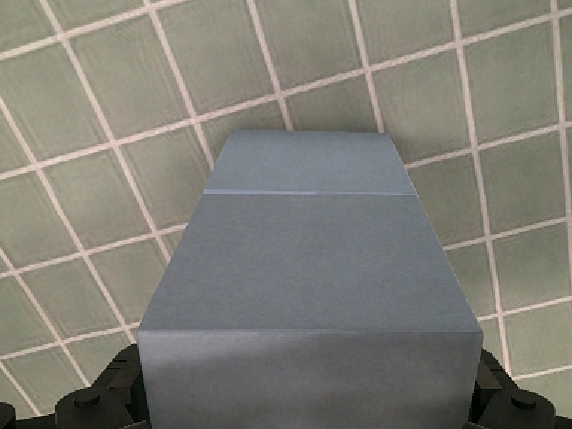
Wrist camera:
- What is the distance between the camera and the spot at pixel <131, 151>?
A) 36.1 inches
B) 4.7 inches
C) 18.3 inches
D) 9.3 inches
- D)
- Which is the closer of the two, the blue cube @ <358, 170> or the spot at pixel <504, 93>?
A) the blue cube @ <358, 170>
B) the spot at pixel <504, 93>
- A)
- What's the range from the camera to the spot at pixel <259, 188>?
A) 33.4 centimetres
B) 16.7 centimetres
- B)
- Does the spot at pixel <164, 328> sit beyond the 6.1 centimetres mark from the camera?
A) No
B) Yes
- B)
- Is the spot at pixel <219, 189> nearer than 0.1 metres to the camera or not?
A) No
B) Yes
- A)
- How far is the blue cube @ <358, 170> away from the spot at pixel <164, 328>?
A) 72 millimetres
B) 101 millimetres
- B)
